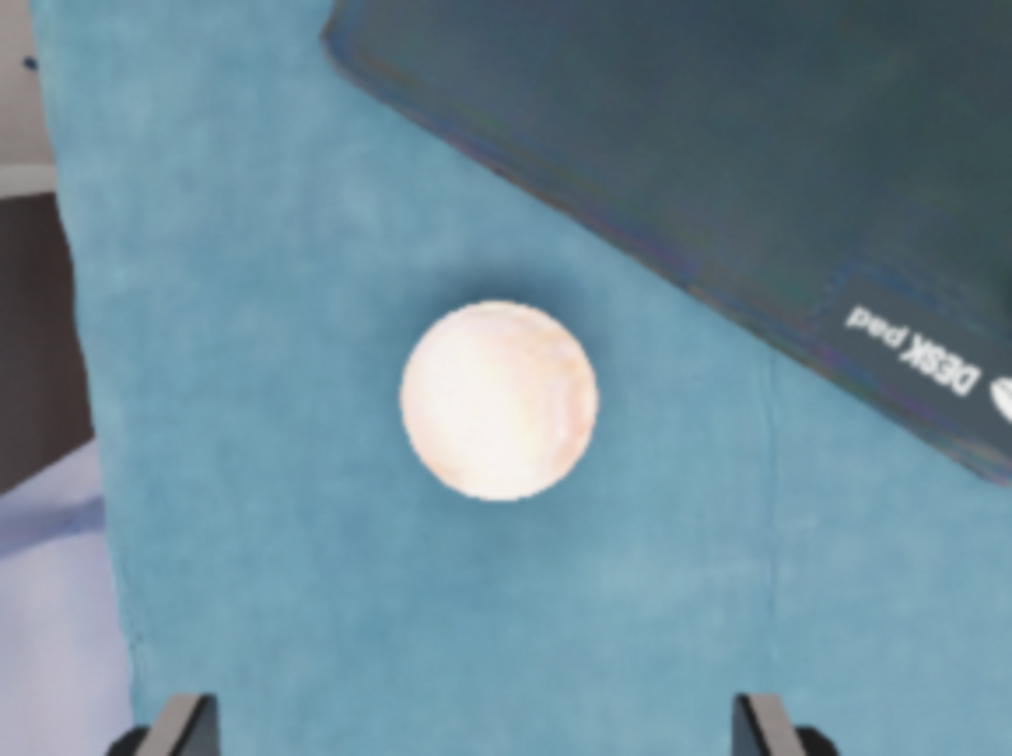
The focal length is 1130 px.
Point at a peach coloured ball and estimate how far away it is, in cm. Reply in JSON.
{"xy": [470, 393], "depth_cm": 35.1}
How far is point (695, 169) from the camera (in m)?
0.391
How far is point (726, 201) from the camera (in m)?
0.391
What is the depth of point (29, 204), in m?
0.545
